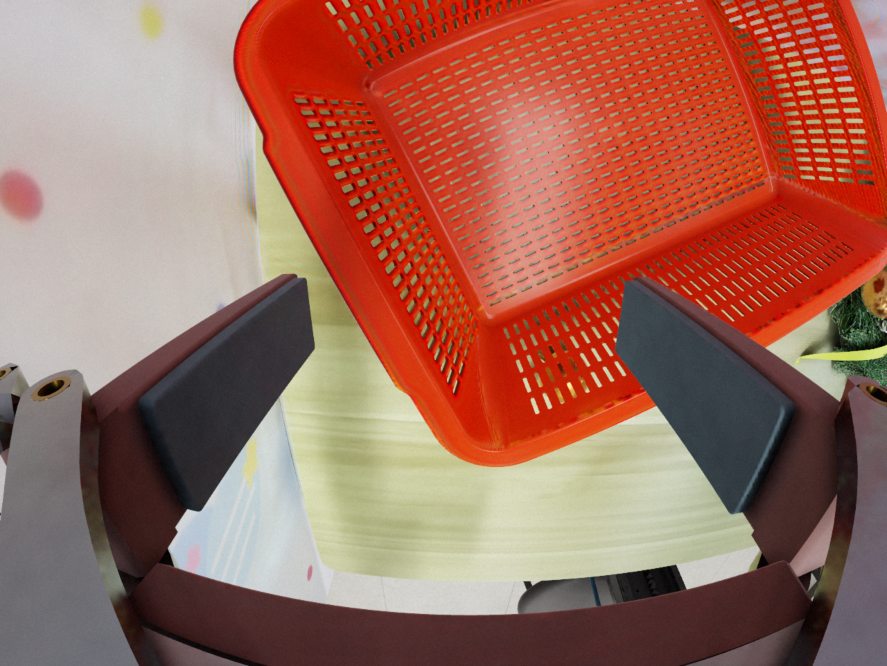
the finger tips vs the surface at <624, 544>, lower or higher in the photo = higher
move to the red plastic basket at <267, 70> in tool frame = 87 mm left; 87 mm up; 66 mm forward
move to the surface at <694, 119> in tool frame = 175 mm right; 92 mm up; 175 mm forward
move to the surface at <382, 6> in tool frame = 55 mm left; 160 mm up; 175 mm forward
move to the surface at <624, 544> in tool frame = 200 mm right; 349 mm down; 173 mm forward
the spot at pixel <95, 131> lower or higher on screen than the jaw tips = higher
